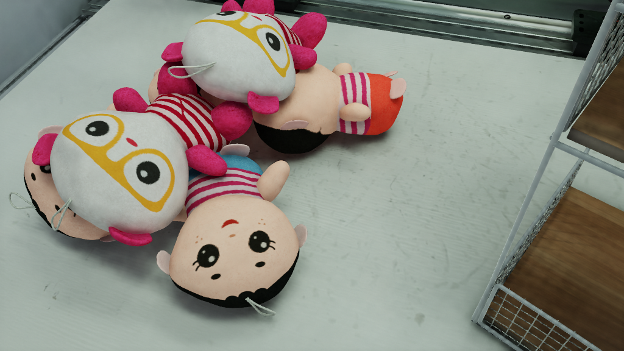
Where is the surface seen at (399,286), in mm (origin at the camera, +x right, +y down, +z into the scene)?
(86, 109, 487)

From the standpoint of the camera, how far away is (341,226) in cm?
53.6

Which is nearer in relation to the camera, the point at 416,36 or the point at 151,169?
the point at 151,169

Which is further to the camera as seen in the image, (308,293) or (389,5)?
(389,5)

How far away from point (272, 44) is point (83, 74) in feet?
1.234

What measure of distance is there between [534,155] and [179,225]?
420 mm

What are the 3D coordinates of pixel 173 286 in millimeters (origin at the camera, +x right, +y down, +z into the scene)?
(-140, 112, 500)

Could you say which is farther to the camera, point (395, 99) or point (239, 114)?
point (395, 99)

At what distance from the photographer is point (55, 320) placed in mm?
483

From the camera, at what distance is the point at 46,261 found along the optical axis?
527mm

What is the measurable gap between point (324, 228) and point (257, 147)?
0.488 ft

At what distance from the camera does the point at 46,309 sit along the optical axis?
0.491 m

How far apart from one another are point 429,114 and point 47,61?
0.579 m

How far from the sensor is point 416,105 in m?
0.653

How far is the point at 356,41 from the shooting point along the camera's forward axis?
751 millimetres

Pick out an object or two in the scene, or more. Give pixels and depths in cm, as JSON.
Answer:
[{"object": "boy stuffed toy", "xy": [259, 239], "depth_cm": 42.6}]

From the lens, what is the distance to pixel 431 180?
57.0 cm

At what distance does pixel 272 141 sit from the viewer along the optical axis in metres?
0.560
